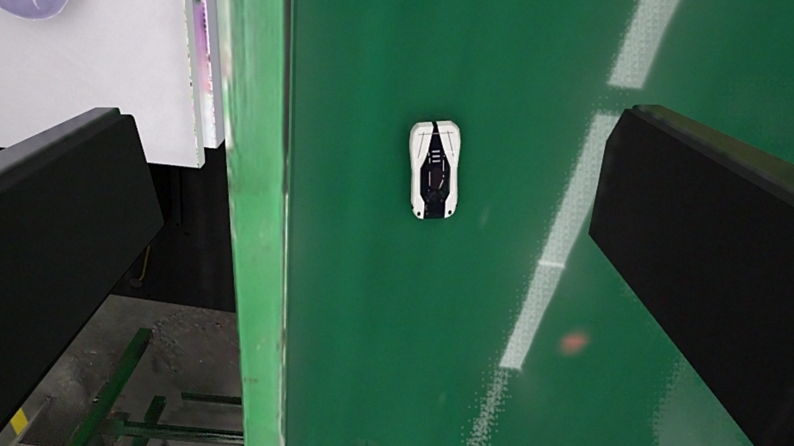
Question: gripper has to go right for the toy car @ [440, 146]?
A: Yes
B: No
Answer: A

Question: How far is the spot at pixel [531, 145] displaced sideways from the gripper fingers?
A: 4 inches to the right
B: 4 inches to the left
Answer: A

Question: The toy car @ [440, 146] — how far ahead of the fingertips along the approach axis?
A: 4 inches
B: 7 inches
C: 14 inches
D: 29 inches
Answer: B

Question: What's the approach distance from the fingertips to the spot at pixel [531, 145]?
A: 8 inches
B: 5 inches
Answer: A

